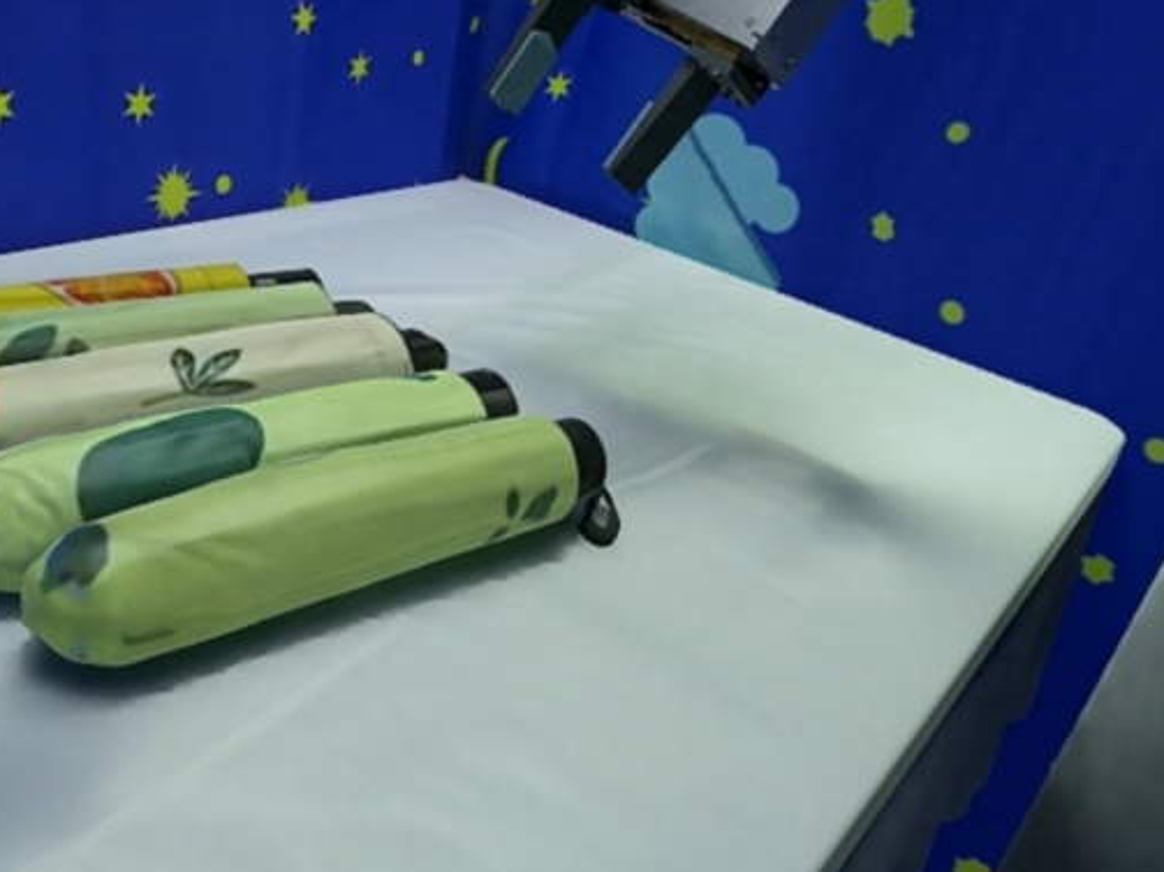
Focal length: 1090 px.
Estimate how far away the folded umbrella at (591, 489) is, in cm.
50.8
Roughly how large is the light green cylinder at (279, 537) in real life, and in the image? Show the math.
Actual span ≈ 23.7 cm
Endpoints: (20, 621), (571, 444)
Span in pixels = √((571 − 20)² + (621 − 444)²) = 579 px
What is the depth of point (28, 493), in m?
0.401
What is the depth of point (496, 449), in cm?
46.4
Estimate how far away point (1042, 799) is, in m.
0.408
